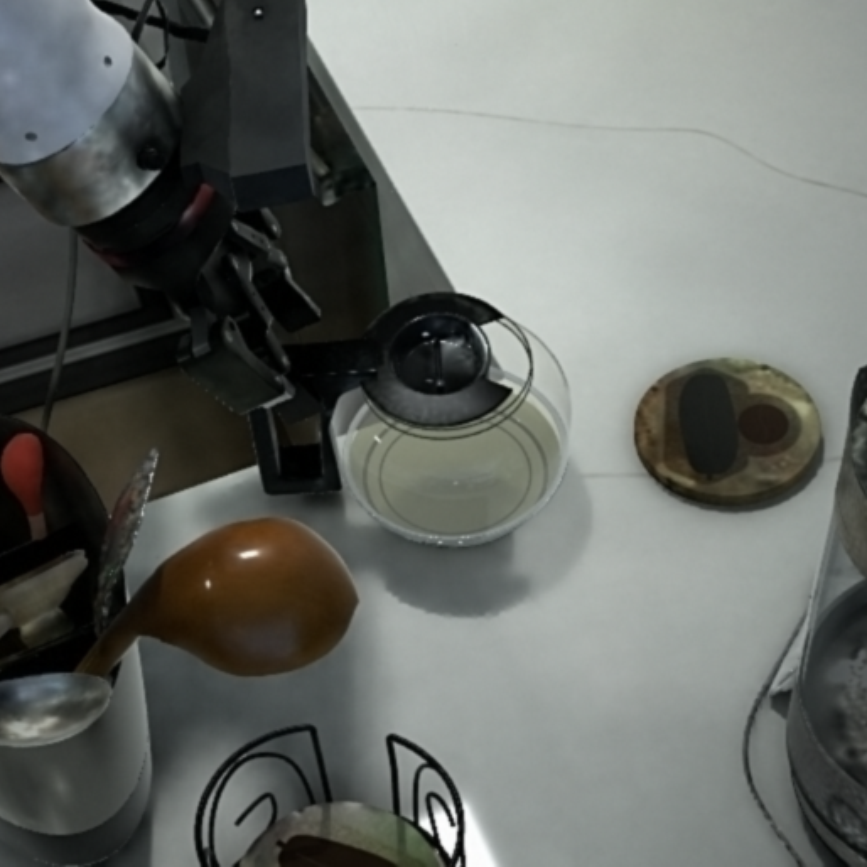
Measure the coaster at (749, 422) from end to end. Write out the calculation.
Real size: about 9.9 cm
Edge pixels: (634, 431), (821, 431)
Size in the image = 821 - 634 = 187 px
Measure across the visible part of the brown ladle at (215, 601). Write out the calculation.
Real size: about 6.2 cm
Edge pixels: (214, 528), (216, 669)
Size in the image = sqrt((216 - 214)^2 + (669 - 528)^2) = 141 px
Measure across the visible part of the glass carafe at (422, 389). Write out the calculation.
Real size: about 12.9 cm
Edge pixels: (380, 524), (454, 291)
Size in the image = sqrt((454 - 380)^2 + (524 - 291)^2) = 244 px
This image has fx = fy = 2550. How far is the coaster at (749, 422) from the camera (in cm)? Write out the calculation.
Depth = focal length * real size / size in the image = 2550 * 9.9 / 187 = 135.0 cm
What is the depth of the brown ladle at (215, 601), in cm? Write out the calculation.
Depth = focal length * real size / size in the image = 2550 * 6.2 / 141 = 112.1 cm
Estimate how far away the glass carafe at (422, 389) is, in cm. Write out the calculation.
Depth = focal length * real size / size in the image = 2550 * 12.9 / 244 = 134.8 cm
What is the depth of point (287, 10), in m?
1.225
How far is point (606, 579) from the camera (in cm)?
133.5
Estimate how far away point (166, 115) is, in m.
1.195
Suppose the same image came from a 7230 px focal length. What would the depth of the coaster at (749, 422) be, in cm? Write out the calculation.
Depth = focal length * real size / size in the image = 7230 * 9.9 / 187 = 382.8 cm
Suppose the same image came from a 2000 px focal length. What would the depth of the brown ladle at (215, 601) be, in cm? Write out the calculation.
Depth = focal length * real size / size in the image = 2000 * 6.2 / 141 = 87.9 cm
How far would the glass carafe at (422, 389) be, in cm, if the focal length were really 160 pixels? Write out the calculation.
Depth = focal length * real size / size in the image = 160 * 12.9 / 244 = 8.5 cm
